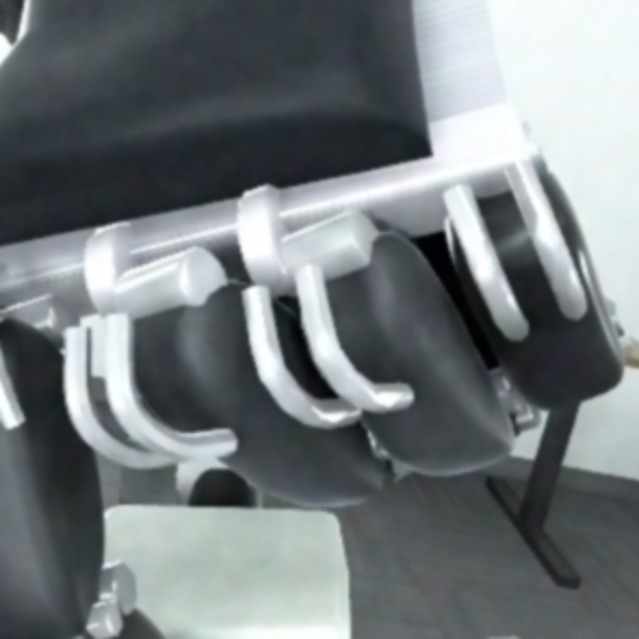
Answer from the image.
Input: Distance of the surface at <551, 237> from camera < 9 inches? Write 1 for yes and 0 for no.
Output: 1
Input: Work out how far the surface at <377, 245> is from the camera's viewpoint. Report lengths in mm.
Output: Approximately 101 millimetres
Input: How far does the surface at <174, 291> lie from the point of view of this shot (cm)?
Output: Approximately 9.9 centimetres
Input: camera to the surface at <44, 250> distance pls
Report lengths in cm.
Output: Approximately 11.6 centimetres
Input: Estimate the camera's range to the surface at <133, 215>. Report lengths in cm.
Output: Approximately 11.3 centimetres
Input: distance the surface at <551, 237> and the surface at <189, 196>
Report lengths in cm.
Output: Approximately 4.2 centimetres
